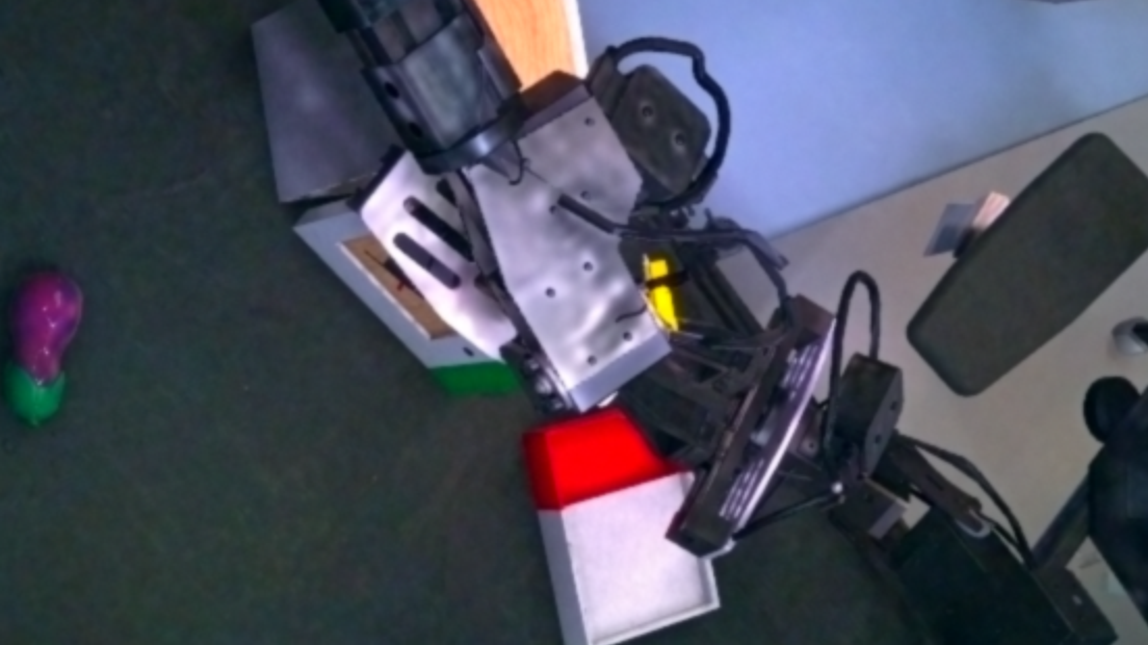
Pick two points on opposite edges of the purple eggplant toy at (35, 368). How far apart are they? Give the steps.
Actual size ≈ 8.2 cm
Opposite edges: (26, 424), (51, 272)
Size in pixels = √((51 - 26)² + (424 - 272)²) = 154 px
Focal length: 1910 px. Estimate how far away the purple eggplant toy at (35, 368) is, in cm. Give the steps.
Depth = focal length × actual size / size in pixels = 1910 × 8.2 / 154 = 101.7 cm
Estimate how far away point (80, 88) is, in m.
1.067
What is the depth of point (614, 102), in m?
0.821
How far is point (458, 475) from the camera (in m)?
1.168
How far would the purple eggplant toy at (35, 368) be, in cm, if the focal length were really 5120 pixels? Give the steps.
Depth = focal length × actual size / size in pixels = 5120 × 8.2 / 154 = 272.6 cm
